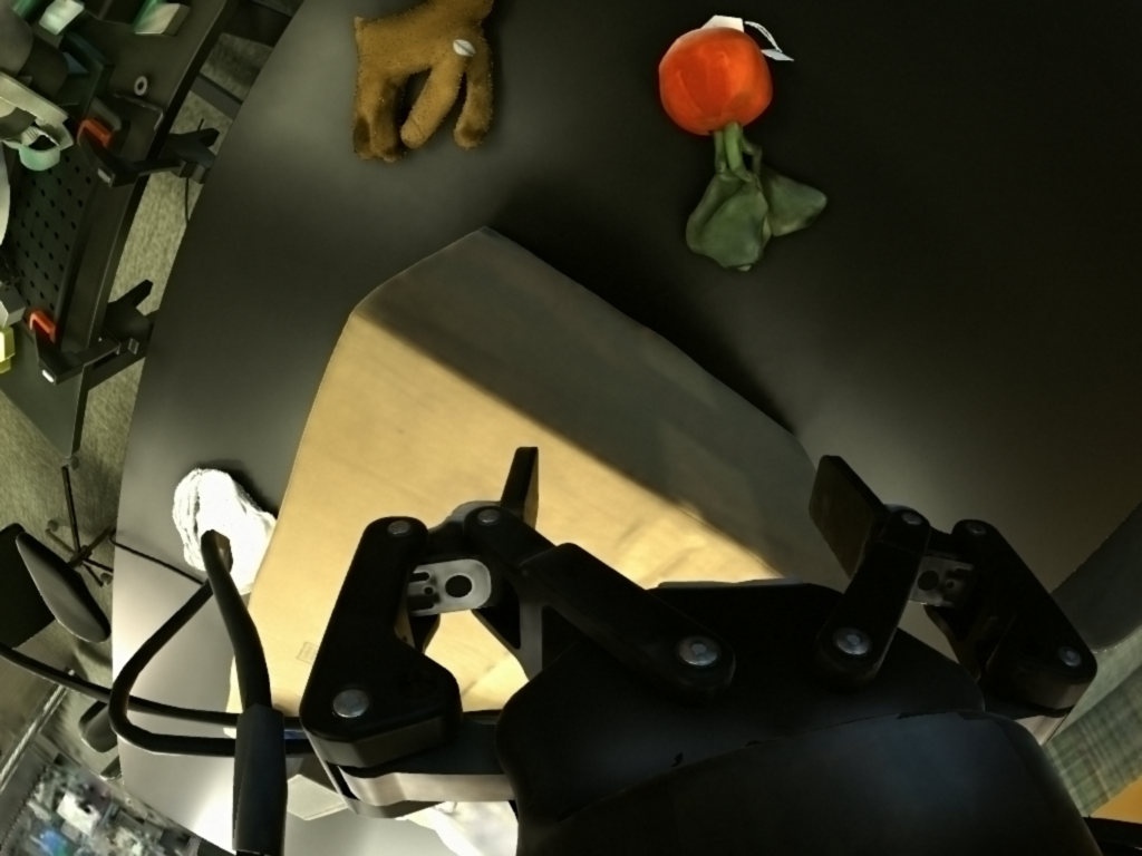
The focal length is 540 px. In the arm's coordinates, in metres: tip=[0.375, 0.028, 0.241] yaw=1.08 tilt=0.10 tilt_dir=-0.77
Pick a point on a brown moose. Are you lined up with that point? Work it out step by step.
Brown moose: pixel (446, 25)
Where the gripper would land: (634, 273)
Error right in the image ~ -0.146 m
Error up in the image ~ 0.205 m
Image right, in the arm's axes = (cos(yaw), sin(yaw)) = (cos(1.08), sin(1.08)) = (0.471, 0.882)
Image up, in the arm's axes = (-sin(yaw), cos(yaw)) = (-0.882, 0.471)
Move = error right * image right + error up * image up = -0.146 * (0.471, 0.882) + 0.205 * (-0.882, 0.471) = (-0.250, -0.032) m
Goal = tip + move = (0.375, 0.028) + (-0.250, -0.032) = (0.125, -0.004) m
Length of the move = sqrt((-0.250)**2 + (-0.032)**2) = 0.252 m
Lined up (within 0.02 m)? 0.252 >= 0.02, so no
